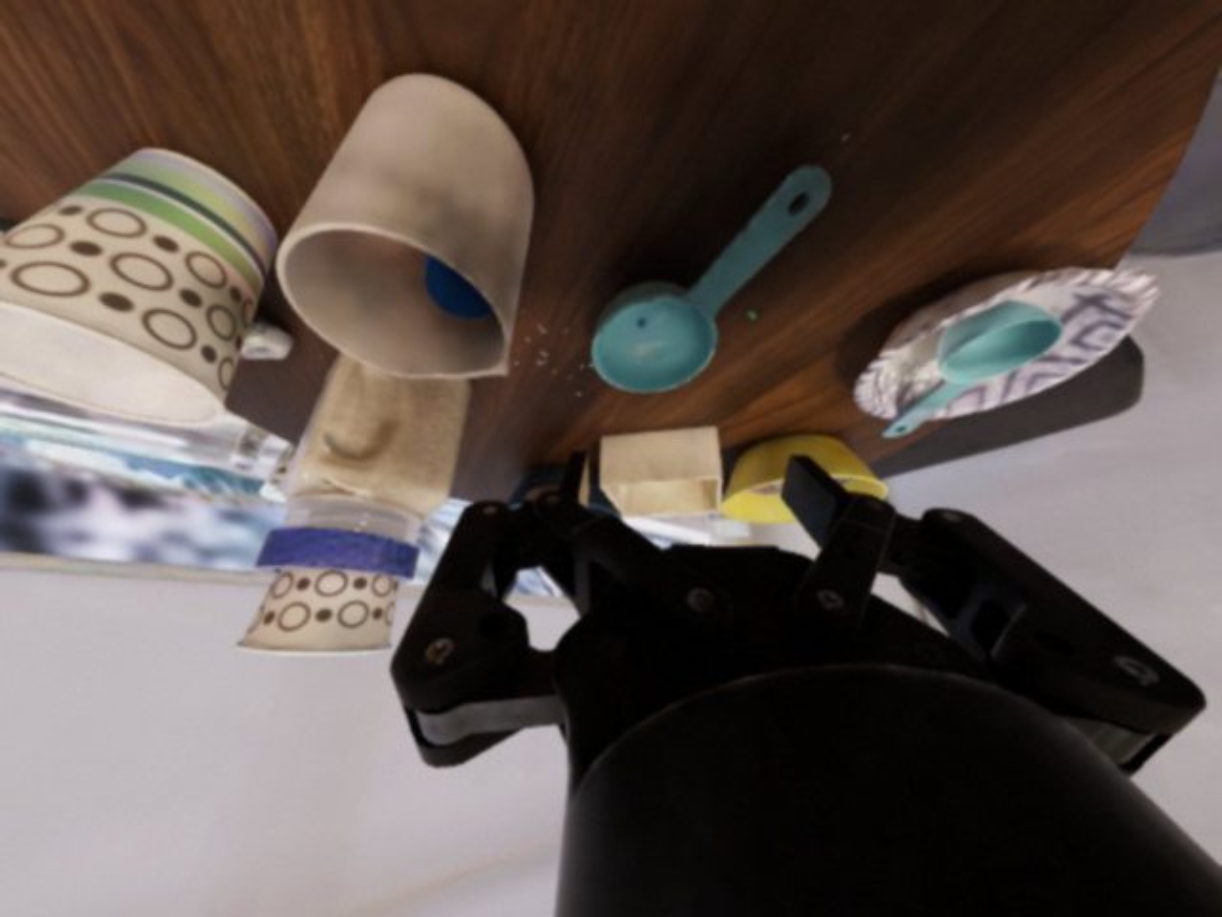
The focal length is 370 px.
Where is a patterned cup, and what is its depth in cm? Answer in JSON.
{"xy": [132, 308], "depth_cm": 14.9}
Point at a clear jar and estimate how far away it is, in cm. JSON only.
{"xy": [382, 459], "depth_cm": 26.5}
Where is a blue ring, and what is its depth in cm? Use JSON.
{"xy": [293, 547], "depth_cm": 23.8}
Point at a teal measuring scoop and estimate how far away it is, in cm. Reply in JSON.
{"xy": [686, 333], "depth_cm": 26.8}
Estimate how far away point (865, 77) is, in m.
0.15
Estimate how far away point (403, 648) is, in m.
0.07
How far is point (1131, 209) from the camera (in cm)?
19.9
